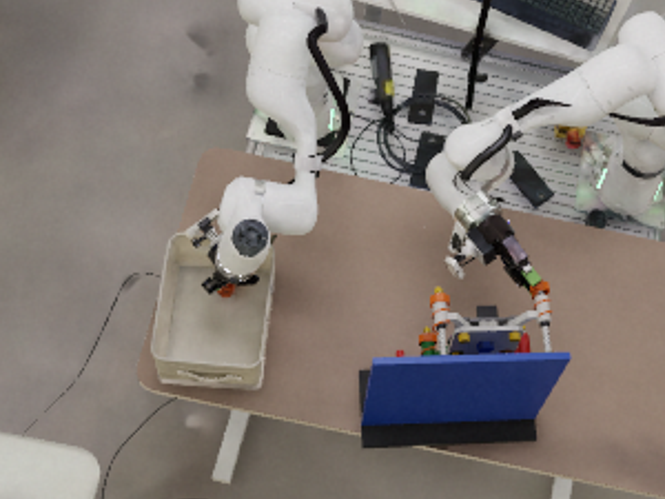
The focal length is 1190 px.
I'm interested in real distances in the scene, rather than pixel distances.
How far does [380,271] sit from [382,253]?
0.146 ft

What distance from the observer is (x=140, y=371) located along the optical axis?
8.370 feet

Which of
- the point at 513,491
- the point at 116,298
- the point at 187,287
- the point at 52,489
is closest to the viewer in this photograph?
the point at 52,489

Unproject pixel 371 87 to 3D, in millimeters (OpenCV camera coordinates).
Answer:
(99, -412, 3052)

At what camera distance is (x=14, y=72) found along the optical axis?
3.918 m

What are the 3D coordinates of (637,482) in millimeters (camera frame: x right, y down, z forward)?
(643, 494, 2478)

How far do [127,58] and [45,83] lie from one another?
0.265 metres

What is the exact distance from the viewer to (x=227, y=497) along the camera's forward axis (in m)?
3.338

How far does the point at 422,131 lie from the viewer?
3001 millimetres

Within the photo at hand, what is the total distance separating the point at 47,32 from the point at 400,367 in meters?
2.267

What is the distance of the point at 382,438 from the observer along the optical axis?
2.489 meters

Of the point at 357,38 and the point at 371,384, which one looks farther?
the point at 357,38

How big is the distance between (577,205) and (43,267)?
1620 mm

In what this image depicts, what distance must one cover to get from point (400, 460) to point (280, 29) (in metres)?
1.564

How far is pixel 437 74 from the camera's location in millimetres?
3057

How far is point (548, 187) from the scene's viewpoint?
292.7cm

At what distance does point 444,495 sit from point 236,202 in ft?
4.639

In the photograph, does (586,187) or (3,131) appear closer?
(586,187)

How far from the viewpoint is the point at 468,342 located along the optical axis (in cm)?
233.7

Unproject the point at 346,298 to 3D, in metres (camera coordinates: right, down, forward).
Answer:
(0.032, 0.107, 2.642)

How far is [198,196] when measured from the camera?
2739mm

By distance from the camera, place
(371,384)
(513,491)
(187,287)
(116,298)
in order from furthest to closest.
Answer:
(116,298) → (513,491) → (187,287) → (371,384)
